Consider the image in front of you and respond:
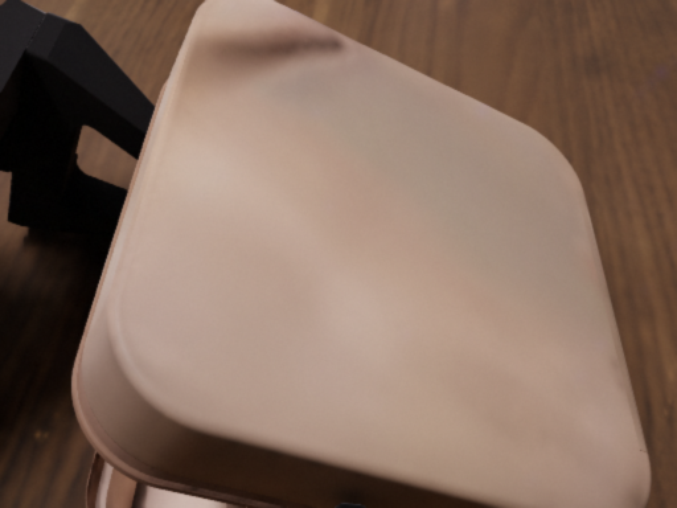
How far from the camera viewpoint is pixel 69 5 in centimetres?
31.1

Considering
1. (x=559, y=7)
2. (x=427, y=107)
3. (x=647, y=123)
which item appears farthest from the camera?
(x=559, y=7)

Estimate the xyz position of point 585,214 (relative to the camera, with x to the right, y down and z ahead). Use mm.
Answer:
(56, -9, 160)

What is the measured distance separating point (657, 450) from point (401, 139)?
0.336 feet

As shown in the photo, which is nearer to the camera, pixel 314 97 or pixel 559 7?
pixel 314 97

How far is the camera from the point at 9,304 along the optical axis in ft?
0.677

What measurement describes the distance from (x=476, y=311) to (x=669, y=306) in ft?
0.346

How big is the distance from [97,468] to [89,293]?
0.240 feet

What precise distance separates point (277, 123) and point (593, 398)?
0.074 metres

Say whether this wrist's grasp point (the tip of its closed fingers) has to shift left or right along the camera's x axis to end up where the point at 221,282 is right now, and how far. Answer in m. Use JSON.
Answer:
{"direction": "left", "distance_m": 0.018}

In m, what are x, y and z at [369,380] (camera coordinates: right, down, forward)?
(0.005, 0.019, 0.104)

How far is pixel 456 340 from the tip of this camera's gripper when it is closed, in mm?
35

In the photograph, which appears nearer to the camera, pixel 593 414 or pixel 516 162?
pixel 593 414

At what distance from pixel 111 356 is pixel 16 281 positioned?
0.140 m

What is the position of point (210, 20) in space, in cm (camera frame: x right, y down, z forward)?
(-2.4, -4.4, 13.4)

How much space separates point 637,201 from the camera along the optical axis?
228 mm

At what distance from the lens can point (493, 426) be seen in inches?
4.35

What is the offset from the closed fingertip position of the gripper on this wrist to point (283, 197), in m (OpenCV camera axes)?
(-0.011, -0.052, 0.010)

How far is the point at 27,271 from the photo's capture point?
0.214 metres

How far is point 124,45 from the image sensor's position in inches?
11.45

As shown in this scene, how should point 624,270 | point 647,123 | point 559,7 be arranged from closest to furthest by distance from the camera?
point 624,270, point 647,123, point 559,7

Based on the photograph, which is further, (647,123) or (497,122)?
(647,123)

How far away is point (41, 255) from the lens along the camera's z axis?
0.218 m

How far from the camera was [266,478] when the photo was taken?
0.099 metres

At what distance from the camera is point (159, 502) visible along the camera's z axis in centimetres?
16.4

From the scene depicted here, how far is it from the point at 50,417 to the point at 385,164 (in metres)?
0.113
